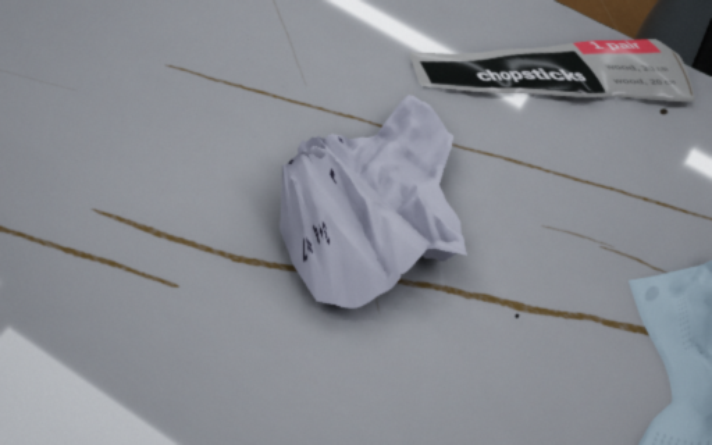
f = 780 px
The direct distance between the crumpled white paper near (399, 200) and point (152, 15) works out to 23 centimeters.
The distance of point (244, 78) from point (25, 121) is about 14 centimeters.
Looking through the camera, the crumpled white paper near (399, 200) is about 48 centimeters away.
